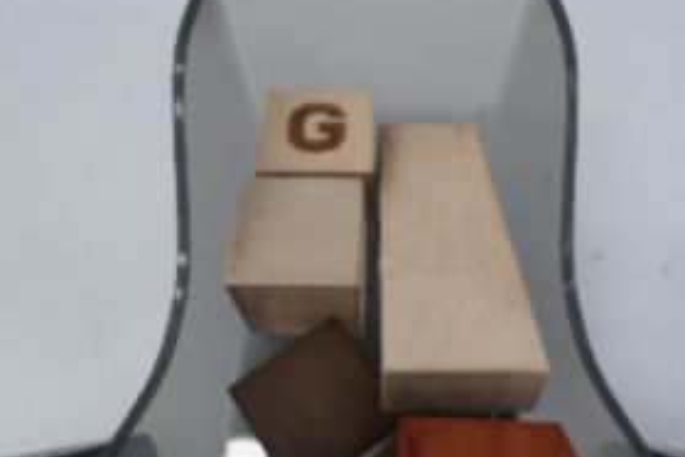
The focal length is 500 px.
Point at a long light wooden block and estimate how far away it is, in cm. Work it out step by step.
Location: (443, 288)
Opposite edges: (380, 270), (520, 267)
Apparent span = √((520 − 380)² + (270 − 267)²) = 140 px
True span ≈ 3.0 cm
Distance from the camera = focal length × true span / apparent span = 500 × 3.0 / 140 = 10.7 cm
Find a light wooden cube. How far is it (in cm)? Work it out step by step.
Location: (313, 271)
Opposite edges: (228, 256), (365, 256)
Apparent span = 365 − 228 = 137 px
True span ≈ 3.1 cm
Distance from the camera = focal length × true span / apparent span = 500 × 3.1 / 137 = 11.3 cm
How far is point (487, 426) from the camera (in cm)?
8.5
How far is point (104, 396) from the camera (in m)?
0.130
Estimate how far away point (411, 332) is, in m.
0.096
